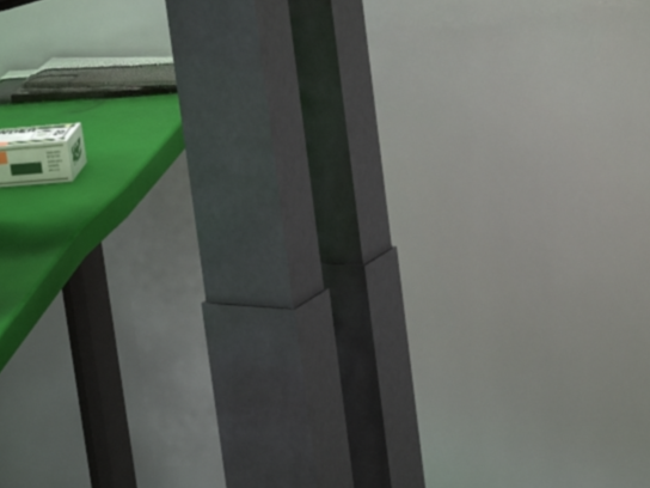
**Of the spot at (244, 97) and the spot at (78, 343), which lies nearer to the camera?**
The spot at (244, 97)

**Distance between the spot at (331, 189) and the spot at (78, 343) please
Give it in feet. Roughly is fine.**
3 ft

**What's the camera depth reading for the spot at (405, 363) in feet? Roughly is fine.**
8 ft

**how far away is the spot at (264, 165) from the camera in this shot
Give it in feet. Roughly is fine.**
8 ft

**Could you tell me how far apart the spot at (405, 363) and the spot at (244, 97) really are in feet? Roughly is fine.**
1 ft

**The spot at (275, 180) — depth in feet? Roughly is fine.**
8 ft

